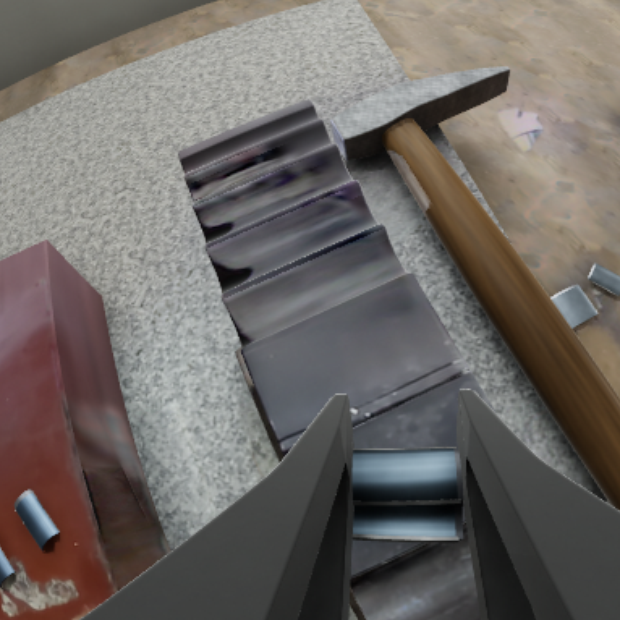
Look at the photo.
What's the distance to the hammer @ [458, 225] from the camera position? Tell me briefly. Looks like 0.261 m.
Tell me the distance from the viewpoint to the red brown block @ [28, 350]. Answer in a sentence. I'd estimate 0.227 m.
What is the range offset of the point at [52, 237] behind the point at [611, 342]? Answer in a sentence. The point at [52, 237] sits 0.067 m further back.
